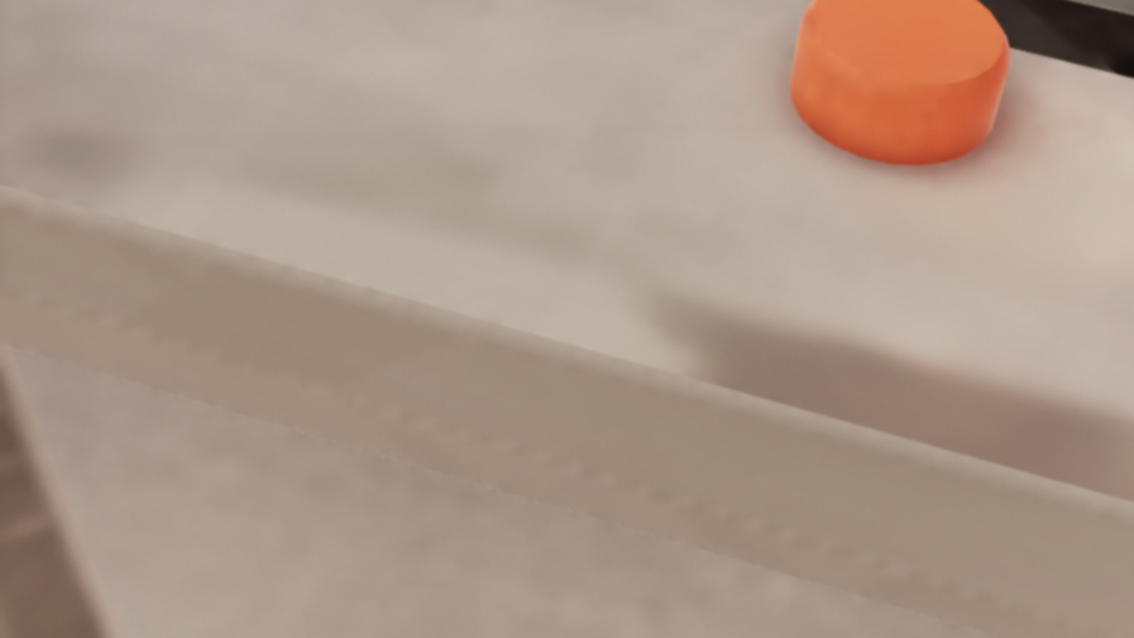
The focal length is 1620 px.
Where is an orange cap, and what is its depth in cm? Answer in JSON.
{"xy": [916, 81], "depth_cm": 20.5}
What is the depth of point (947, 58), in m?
0.209
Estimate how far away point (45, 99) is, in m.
0.204
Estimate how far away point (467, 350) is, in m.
0.187
